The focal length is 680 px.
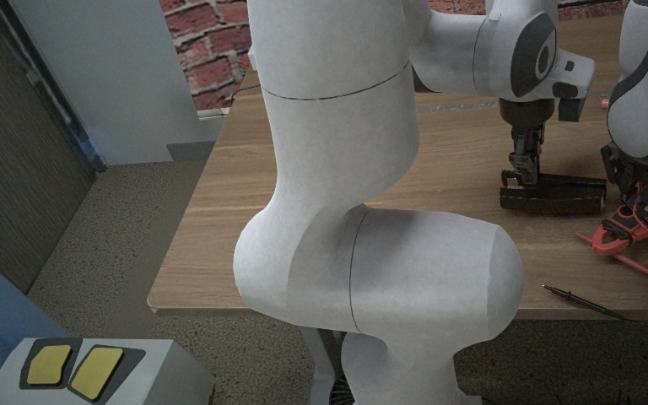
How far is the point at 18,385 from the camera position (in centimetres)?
184.1

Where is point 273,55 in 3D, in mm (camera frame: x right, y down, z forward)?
(-33, -96, 446)

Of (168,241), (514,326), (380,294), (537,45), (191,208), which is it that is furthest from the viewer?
(168,241)

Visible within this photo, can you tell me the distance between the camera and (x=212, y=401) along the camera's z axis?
77.51 inches

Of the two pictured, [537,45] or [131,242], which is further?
[131,242]

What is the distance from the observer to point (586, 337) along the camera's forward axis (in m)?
1.84

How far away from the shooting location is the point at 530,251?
3.260 feet

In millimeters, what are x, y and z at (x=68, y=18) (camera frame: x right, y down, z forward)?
(-923, -667, 2462)

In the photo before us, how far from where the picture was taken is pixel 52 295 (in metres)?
2.46

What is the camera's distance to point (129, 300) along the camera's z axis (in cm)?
235.1

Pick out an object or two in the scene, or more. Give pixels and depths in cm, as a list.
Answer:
- stapler (574, 195): 99.4 cm

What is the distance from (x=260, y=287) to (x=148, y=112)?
7.454 ft

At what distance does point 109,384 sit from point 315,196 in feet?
4.80

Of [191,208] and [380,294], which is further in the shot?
[191,208]

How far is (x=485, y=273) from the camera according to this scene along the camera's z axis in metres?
0.52

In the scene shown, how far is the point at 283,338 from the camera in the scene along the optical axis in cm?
207.6

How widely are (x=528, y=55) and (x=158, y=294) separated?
683 millimetres

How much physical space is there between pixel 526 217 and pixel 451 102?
33.3cm
